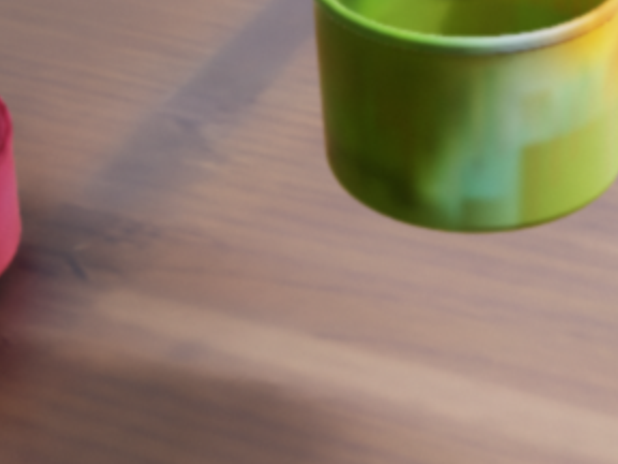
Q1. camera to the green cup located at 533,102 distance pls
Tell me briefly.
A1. Roughly 0.294 meters.

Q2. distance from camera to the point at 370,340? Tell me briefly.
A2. 0.400 meters.

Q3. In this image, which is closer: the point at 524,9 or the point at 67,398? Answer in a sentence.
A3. That would be the point at 524,9.

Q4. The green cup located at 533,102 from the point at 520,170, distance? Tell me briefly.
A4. Around 0.012 meters.

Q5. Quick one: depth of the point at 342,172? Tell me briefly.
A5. 0.315 meters from the camera.

